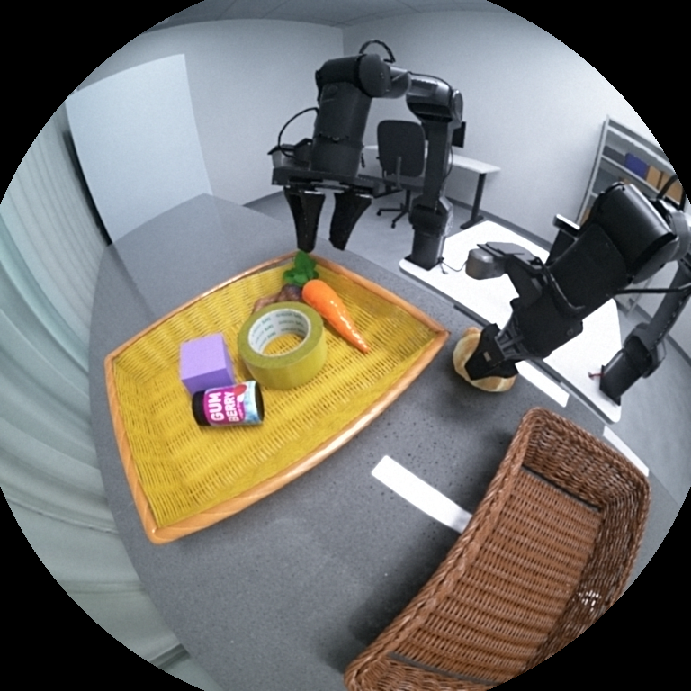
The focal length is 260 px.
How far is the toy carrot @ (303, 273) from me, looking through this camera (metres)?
approximately 0.386 meters
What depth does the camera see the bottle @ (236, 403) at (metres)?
approximately 0.240 meters
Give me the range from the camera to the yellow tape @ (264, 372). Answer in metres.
approximately 0.274 meters
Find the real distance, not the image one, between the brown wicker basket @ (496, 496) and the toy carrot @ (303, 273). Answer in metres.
approximately 0.377 meters
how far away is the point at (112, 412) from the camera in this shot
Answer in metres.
approximately 0.194 meters
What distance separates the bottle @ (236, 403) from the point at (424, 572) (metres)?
approximately 0.254 meters
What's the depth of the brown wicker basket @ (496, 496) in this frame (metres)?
approximately 0.162 meters
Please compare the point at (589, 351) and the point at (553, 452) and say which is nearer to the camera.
the point at (553, 452)
